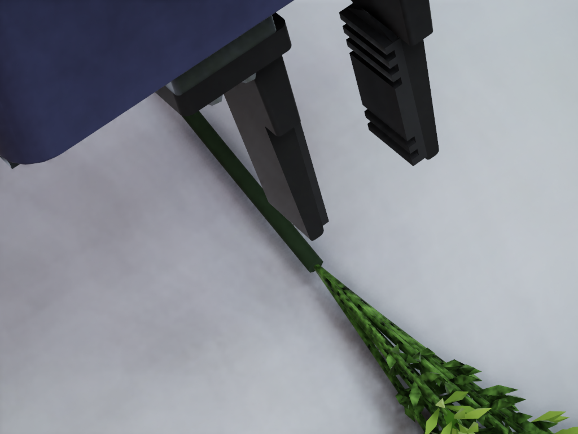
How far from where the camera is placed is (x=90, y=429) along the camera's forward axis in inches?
20.47

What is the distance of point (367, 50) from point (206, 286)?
10.5 centimetres

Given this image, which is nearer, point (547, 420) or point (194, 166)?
point (547, 420)

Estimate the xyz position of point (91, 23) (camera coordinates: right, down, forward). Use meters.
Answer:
(-0.034, -0.033, 0.377)

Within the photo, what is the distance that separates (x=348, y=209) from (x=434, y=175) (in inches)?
0.98

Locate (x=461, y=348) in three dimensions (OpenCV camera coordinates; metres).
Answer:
(0.042, 0.032, 0.538)

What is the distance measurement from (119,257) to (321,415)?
2.57 inches

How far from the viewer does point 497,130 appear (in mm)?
571

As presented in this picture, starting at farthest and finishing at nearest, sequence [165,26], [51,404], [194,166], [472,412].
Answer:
[194,166] → [51,404] → [472,412] → [165,26]

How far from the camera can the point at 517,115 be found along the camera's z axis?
574 mm

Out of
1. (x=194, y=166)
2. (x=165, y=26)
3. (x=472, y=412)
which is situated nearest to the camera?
(x=165, y=26)

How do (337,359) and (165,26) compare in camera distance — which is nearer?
(165,26)

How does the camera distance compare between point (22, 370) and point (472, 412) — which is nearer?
point (472, 412)

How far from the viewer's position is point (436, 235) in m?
0.554

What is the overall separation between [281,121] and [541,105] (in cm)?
15.6

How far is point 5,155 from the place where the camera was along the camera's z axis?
0.389 meters

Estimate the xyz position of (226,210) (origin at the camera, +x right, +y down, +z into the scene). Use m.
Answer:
(-0.016, -0.002, 0.553)

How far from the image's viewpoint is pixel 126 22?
1.252ft

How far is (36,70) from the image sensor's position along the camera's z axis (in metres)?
0.375

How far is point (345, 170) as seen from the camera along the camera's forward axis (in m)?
0.562

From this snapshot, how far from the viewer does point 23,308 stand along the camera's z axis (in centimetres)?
53.5

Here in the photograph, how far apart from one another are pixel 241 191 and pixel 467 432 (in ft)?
0.341

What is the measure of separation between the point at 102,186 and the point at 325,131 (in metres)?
0.060
